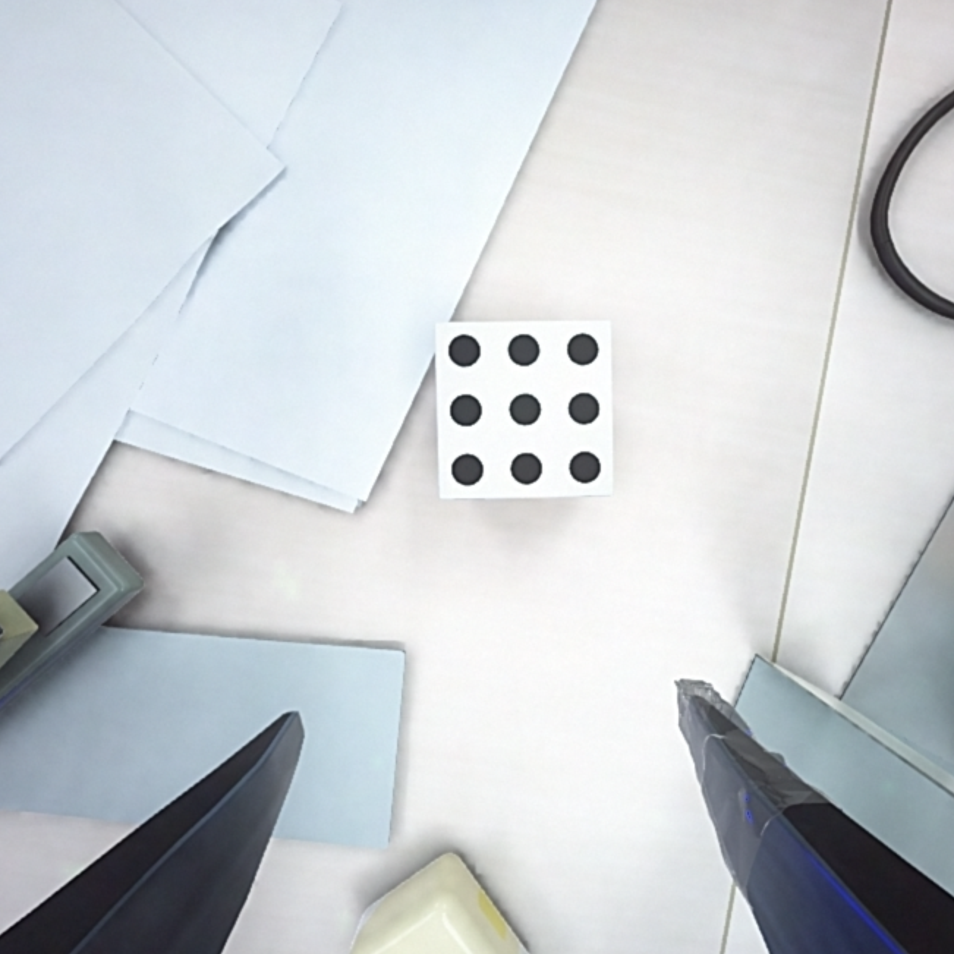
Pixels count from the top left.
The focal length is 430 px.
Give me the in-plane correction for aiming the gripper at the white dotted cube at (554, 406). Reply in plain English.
To face the white dotted cube at (554, 406) head-on, the hand should translate 1.8 cm right and 5.9 cm up.

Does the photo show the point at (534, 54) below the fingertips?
No.

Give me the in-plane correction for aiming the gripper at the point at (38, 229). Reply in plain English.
To face the point at (38, 229) head-on, the hand should translate 19.2 cm left and 12.1 cm up.

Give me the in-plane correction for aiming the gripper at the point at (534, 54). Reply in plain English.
To face the point at (534, 54) head-on, the hand should translate 1.6 cm right and 19.3 cm up.

